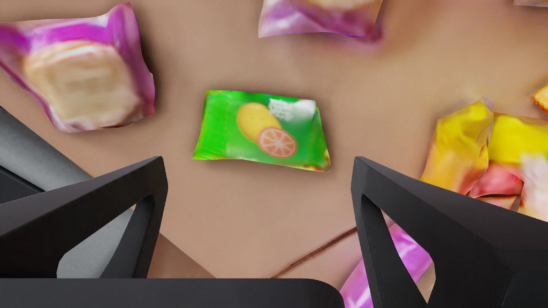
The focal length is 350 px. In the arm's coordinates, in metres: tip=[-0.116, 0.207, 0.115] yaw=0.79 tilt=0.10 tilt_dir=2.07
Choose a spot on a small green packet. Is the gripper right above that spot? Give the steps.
Small green packet: pixel (280, 123)
Where the gripper would land: (259, 133)
Gap right in the image ≈ 0.009 m
Gap up in the image ≈ 0.003 m
Image right, in the arm's axes = (cos(yaw), sin(yaw)) = (cos(0.79), sin(0.79)) = (0.704, 0.710)
Image up, in the arm's axes = (-sin(yaw), cos(yaw)) = (-0.710, 0.704)
Move = gap right × image right + gap up × image up = 0.009 × (0.704, 0.710) + 0.003 × (-0.710, 0.704) = (0.004, 0.009) m
Target = tip + move = (-0.116, 0.207) + (0.004, 0.009) = (-0.112, 0.216) m
Distance to move = √(0.004² + 0.009²) = 0.010 m
Lined up (within 0.02 m)? 0.010 < 0.02, so yes
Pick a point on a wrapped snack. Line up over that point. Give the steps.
Wrapped snack: pixel (61, 69)
Where the gripper would land: (259, 133)
Gap right in the image ≈ -0.078 m
Gap up in the image ≈ 0.029 m
Image right, in the arm's axes = (cos(yaw), sin(yaw)) = (cos(0.79), sin(0.79)) = (0.704, 0.710)
Image up, in the arm's axes = (-sin(yaw), cos(yaw)) = (-0.710, 0.704)
Move = gap right × image right + gap up × image up = -0.078 × (0.704, 0.710) + 0.029 × (-0.710, 0.704) = (-0.076, -0.035) m
Target = tip + move = (-0.116, 0.207) + (-0.076, -0.035) = (-0.192, 0.172) m
Distance to move = √((-0.076)² + (-0.035)²) = 0.084 m
Lined up already (within 0.02 m)? 0.084 ≥ 0.02, so no
